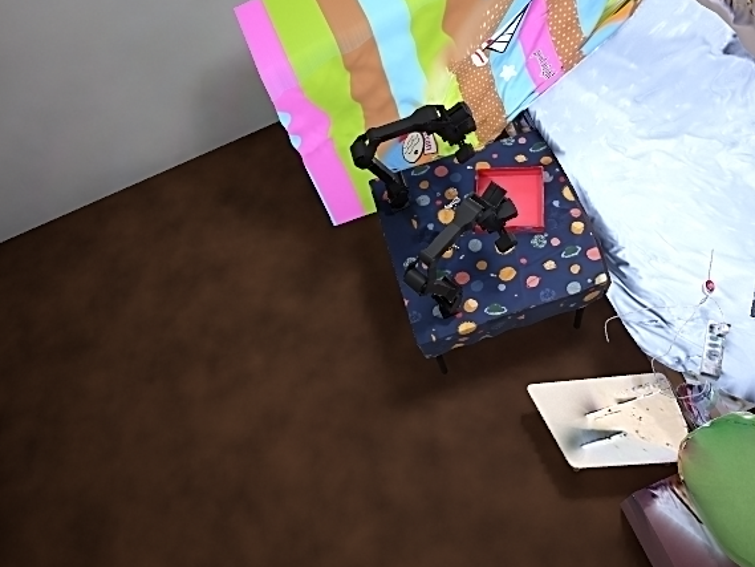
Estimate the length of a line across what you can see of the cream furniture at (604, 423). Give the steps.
Actual size ≈ 43.8 cm
Edges: (549, 429), (683, 417)
Size in pixels = sqrt((683 - 549)^2 + (429 - 417)^2) = 135 px
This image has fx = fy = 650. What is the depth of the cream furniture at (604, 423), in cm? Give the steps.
Depth = focal length * actual size / size in pixels = 650 * 43.8 / 135 = 210.9 cm
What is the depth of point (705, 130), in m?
2.249
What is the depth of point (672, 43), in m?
2.431
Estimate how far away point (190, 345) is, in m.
2.917
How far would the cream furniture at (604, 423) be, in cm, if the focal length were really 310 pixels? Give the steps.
Depth = focal length * actual size / size in pixels = 310 * 43.8 / 135 = 100.6 cm
